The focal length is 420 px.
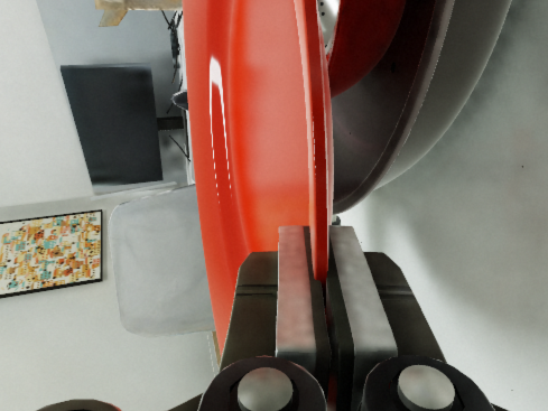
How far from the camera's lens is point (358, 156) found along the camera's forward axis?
310mm

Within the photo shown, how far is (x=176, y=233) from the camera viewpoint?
4.993 ft

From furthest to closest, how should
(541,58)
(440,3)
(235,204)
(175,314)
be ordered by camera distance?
(175,314) → (235,204) → (541,58) → (440,3)

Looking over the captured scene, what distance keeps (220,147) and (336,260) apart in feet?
0.701

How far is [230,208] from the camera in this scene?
0.871 feet

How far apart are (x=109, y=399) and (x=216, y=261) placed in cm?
174.8

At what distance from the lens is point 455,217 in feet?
0.741

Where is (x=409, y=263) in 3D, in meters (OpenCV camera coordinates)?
(0.090, 0.039, 0.277)

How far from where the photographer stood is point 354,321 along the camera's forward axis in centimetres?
5.3

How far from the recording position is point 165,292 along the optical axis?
4.755ft

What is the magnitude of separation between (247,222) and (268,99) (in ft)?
0.290

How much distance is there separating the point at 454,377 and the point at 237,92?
0.658ft

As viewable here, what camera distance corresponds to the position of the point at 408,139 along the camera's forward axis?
17.5cm

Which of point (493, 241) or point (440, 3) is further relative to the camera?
point (493, 241)

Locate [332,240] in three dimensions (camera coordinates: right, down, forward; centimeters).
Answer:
(1.0, 0.6, 7.4)

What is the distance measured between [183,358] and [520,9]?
191.6 centimetres

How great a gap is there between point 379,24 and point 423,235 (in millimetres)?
126

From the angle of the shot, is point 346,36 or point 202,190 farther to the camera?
point 202,190

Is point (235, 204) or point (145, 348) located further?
point (145, 348)

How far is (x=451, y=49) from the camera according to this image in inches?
5.83

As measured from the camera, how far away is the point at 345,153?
32.5 cm

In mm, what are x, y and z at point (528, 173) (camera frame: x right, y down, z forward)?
(108, -14, 177)

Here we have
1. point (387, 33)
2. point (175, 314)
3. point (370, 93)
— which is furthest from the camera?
point (175, 314)
